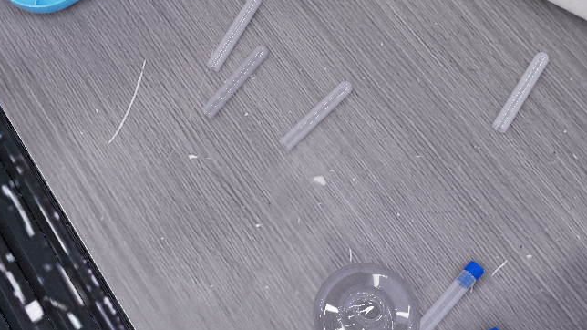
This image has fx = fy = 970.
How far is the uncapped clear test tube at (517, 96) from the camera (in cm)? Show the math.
Real size ≈ 7.6 cm
Edge pixels: (497, 130), (544, 53)
Size in the image = √((544 - 497)² + (130 - 53)²) = 90 px
Depth = focal length · real size / size in the image = 970 · 7.6 / 90 = 81.9 cm
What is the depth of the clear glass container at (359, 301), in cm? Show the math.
Real size ≈ 7.6 cm
Edge pixels: (312, 317), (420, 317)
Size in the image = 420 - 312 = 108 px
Depth = focal length · real size / size in the image = 970 · 7.6 / 108 = 68.3 cm
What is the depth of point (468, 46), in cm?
82.1
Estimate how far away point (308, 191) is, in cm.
78.8
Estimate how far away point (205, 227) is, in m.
0.786
